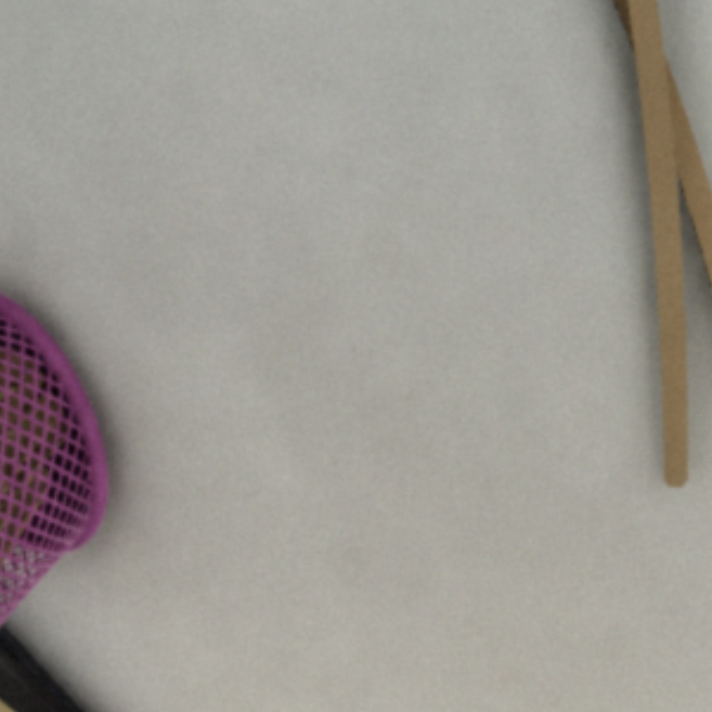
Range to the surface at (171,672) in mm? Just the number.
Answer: 185
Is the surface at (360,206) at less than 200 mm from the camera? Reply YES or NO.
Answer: YES
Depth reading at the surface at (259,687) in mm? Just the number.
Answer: 174
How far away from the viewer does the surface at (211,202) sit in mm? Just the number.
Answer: 125
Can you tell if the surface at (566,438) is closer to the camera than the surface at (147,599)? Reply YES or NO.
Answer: YES
